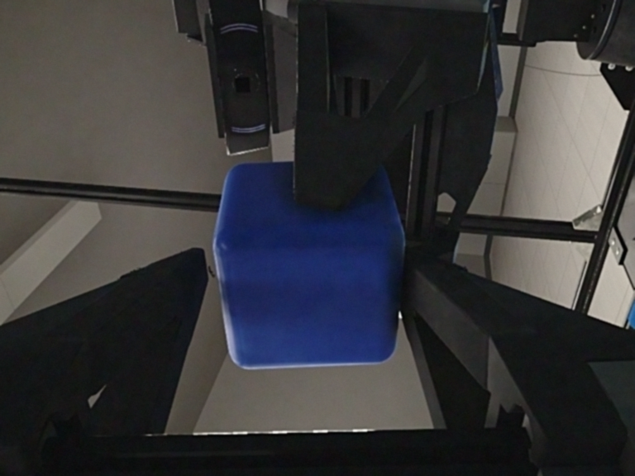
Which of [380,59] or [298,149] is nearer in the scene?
[298,149]

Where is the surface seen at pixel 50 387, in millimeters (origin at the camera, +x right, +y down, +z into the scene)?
(-40, 22, 84)

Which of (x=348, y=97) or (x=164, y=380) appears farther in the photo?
(x=348, y=97)

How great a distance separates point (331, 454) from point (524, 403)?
30mm

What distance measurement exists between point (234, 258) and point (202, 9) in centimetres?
41.6

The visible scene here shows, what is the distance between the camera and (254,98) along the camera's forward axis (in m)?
0.29

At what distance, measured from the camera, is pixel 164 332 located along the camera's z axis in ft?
0.47

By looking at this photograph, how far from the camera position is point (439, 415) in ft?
0.41

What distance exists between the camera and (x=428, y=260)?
141 mm

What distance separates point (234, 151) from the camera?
0.31 m

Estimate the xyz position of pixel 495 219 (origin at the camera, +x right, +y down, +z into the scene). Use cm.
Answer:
(24.0, -2.5, 75.5)

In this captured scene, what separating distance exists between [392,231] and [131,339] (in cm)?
6.1

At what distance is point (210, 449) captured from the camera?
0.276ft

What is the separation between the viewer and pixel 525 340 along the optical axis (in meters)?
0.09

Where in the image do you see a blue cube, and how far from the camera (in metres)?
(264, 242), 0.128 metres

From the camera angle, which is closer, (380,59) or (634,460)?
(634,460)

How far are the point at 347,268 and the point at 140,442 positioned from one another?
62 millimetres

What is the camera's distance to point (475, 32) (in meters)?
0.16
